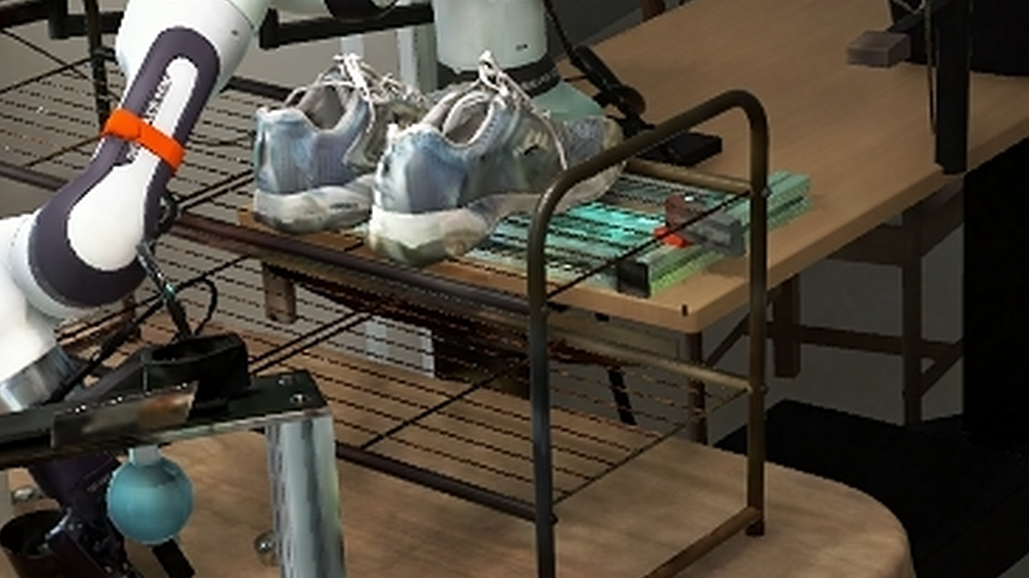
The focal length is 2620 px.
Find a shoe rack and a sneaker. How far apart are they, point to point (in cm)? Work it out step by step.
Shoe rack: pixel (280, 246), depth ≈ 209.6 cm
Sneaker: pixel (503, 142), depth ≈ 203.4 cm
Offset across the image ≈ 18.7 cm
Depth offset = 209.6 - 203.4 = 6.2 cm
Total distance = √(offset across the image² + depth offset²) = √(18.7² + 6.2²) = 19.7 cm
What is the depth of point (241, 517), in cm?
237.1
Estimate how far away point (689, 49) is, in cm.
323.4
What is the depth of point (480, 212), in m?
2.041
